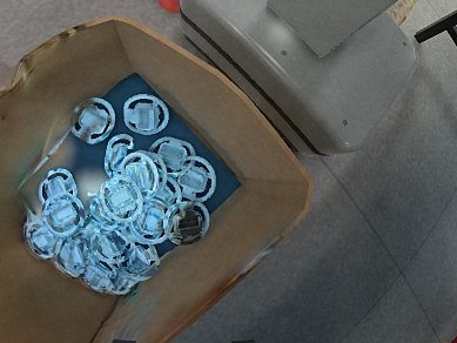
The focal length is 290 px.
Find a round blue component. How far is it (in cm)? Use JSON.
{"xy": [155, 221], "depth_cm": 63.1}
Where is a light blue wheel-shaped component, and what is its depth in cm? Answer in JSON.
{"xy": [136, 173], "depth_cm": 59.8}
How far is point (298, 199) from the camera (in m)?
0.389
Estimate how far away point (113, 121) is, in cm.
61.3
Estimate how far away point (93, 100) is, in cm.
62.2
